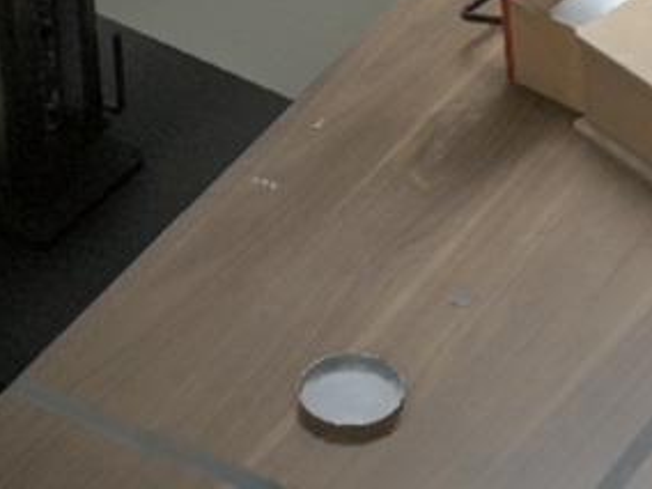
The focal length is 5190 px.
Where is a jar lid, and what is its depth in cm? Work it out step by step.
Position in the image: (354, 398)
Edges: (296, 394), (404, 394)
Size in pixels = 404 - 296 = 108 px
True size ≈ 8.8 cm
Distance = focal length × true size / size in pixels = 5190 × 8.8 / 108 = 422.9 cm
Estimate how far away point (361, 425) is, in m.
4.180
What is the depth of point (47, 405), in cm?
421.7
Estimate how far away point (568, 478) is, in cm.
415.1
